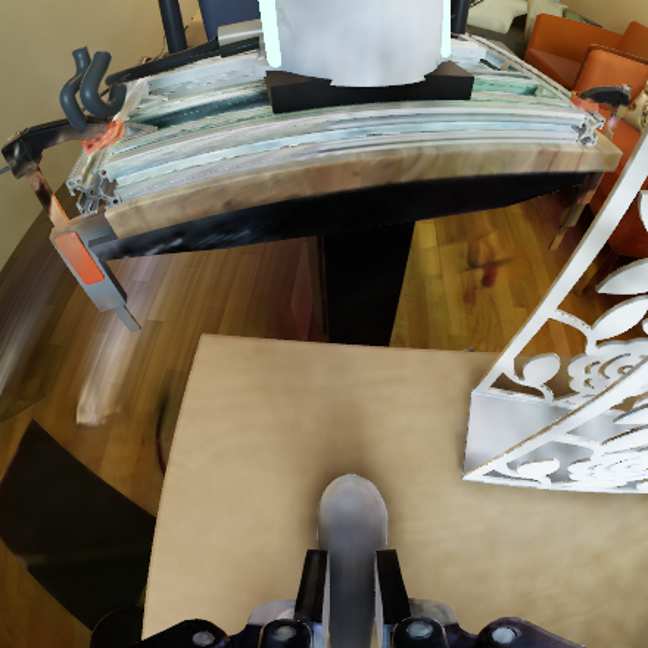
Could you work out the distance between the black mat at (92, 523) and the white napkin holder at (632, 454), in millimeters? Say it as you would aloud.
One thousand eighty-three millimetres

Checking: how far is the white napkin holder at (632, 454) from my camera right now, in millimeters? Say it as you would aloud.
Seventy-five millimetres

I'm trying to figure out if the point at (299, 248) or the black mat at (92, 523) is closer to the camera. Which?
The black mat at (92, 523)

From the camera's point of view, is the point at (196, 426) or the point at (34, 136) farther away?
The point at (34, 136)

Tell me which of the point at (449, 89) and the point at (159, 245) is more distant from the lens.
The point at (159, 245)

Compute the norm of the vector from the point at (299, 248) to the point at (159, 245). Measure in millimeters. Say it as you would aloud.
Nine hundred forty-two millimetres

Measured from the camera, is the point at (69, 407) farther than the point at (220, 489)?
Yes

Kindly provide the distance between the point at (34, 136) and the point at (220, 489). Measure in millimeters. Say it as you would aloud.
Three hundred five millimetres

